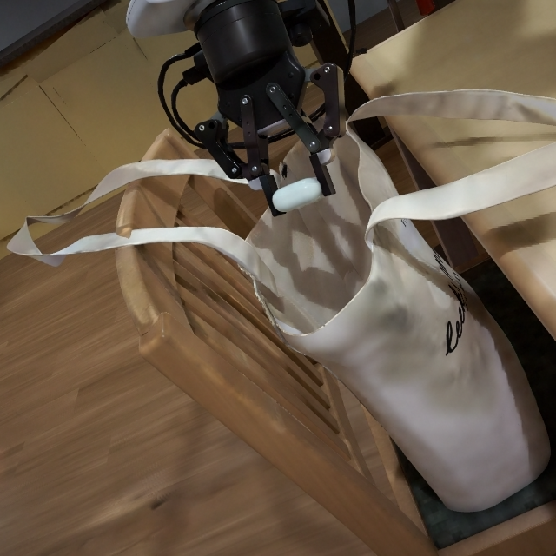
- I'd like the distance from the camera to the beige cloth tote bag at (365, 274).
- 804 mm.
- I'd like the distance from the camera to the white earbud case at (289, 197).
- 519 mm.
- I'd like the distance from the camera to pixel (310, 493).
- 560 mm.
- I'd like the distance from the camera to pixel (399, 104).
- 601 mm.
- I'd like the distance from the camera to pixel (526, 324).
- 846 mm.
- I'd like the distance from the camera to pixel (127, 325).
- 2349 mm.
